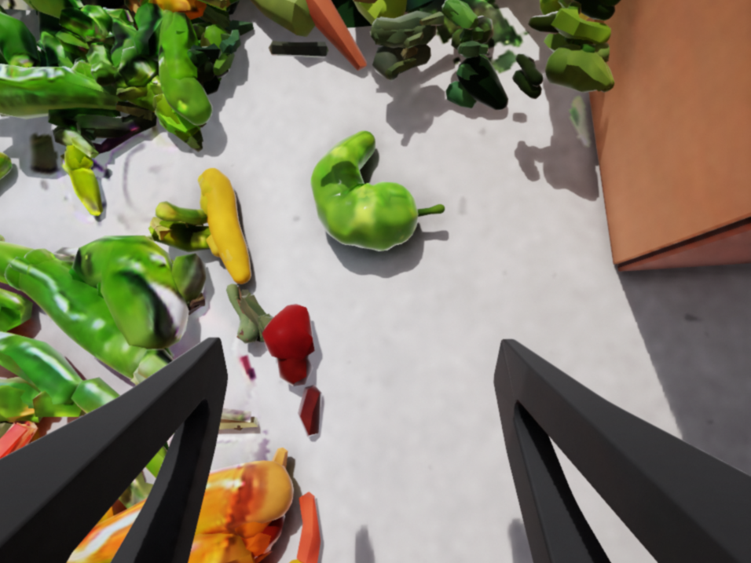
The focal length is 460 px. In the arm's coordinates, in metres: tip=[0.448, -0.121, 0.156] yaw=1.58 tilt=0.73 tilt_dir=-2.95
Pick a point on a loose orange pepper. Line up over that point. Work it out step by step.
Loose orange pepper: pixel (243, 504)
Going straight down, the gripper lands at: (398, 350)
Gap right in the picture: about -0.066 m
Gap up in the picture: about -0.065 m
Picture right, in the arm's axes = (cos(yaw), sin(yaw)) = (cos(1.58), sin(1.58)) = (-0.009, 1.000)
Picture up, in the arm's axes = (-sin(yaw), cos(yaw)) = (-1.000, -0.009)
Move = gap right * picture right + gap up * picture up = -0.066 * (-0.009, 1.000) + (-0.065) * (-1.000, -0.009) = (0.066, -0.065) m
New position = tip + move = (0.448, -0.121) + (0.066, -0.065) = (0.514, -0.186) m
Distance to move = sqrt(0.066^2 + (-0.065)^2) = 0.093 m
Already lined up (within 0.02 m)? 0.093 >= 0.02, so no
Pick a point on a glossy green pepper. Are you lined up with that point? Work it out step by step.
Glossy green pepper: pixel (352, 222)
Going straight down, the gripper lands at: (398, 350)
Gap right in the picture: about -0.017 m
Gap up in the picture: about 0.058 m
Picture right, in the arm's axes = (cos(yaw), sin(yaw)) = (cos(1.58), sin(1.58)) = (-0.009, 1.000)
Picture up, in the arm's axes = (-sin(yaw), cos(yaw)) = (-1.000, -0.009)
Move = gap right * picture right + gap up * picture up = -0.017 * (-0.009, 1.000) + 0.058 * (-1.000, -0.009) = (-0.058, -0.018) m
New position = tip + move = (0.448, -0.121) + (-0.058, -0.018) = (0.390, -0.139) m
Distance to move = sqrt((-0.058)^2 + (-0.018)^2) = 0.061 m
Lined up (within 0.02 m)? 0.061 >= 0.02, so no
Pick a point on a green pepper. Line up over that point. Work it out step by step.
Green pepper: pixel (3, 258)
Going straight down, the gripper lands at: (398, 350)
Gap right in the picture: about -0.206 m
Gap up in the picture: about 0.048 m
Picture right, in the arm's axes = (cos(yaw), sin(yaw)) = (cos(1.58), sin(1.58)) = (-0.009, 1.000)
Picture up, in the arm's axes = (-sin(yaw), cos(yaw)) = (-1.000, -0.009)
Move = gap right * picture right + gap up * picture up = -0.206 * (-0.009, 1.000) + 0.048 * (-1.000, -0.009) = (-0.046, -0.206) m
New position = tip + move = (0.448, -0.121) + (-0.046, -0.206) = (0.402, -0.327) m
Distance to move = sqrt((-0.046)^2 + (-0.206)^2) = 0.211 m
Already lined up (within 0.02 m)? 0.211 >= 0.02, so no
